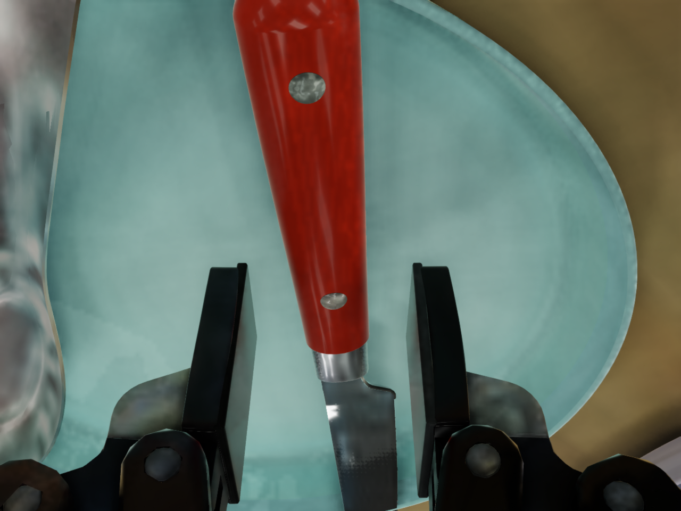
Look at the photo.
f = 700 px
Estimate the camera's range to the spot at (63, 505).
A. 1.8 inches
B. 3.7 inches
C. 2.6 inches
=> B. 3.7 inches
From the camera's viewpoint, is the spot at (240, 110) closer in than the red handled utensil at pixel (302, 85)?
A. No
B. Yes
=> A. No
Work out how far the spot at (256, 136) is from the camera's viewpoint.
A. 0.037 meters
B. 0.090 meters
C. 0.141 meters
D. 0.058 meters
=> C. 0.141 meters
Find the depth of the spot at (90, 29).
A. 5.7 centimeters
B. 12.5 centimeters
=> B. 12.5 centimeters
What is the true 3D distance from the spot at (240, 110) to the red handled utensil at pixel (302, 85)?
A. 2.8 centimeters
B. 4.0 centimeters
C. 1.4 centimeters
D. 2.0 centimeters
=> B. 4.0 centimeters
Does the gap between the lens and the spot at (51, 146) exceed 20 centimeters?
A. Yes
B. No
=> B. No
